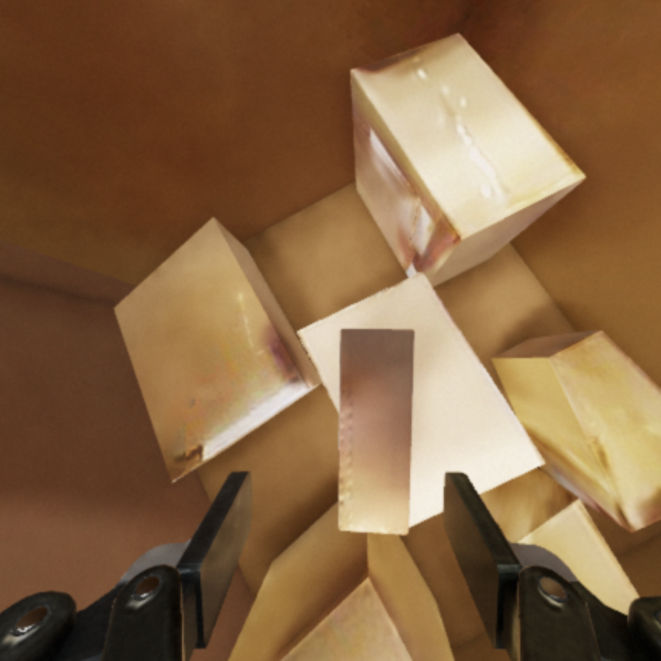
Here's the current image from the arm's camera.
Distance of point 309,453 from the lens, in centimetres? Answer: Approximately 42.4 centimetres.
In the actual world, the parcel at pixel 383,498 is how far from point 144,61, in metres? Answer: Approximately 0.348 metres.
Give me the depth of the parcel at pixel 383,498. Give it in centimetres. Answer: Approximately 18.4 centimetres.
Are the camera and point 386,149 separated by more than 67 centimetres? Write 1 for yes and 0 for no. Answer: 0
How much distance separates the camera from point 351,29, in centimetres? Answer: Approximately 24.4 centimetres.
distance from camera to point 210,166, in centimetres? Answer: Approximately 31.3 centimetres.
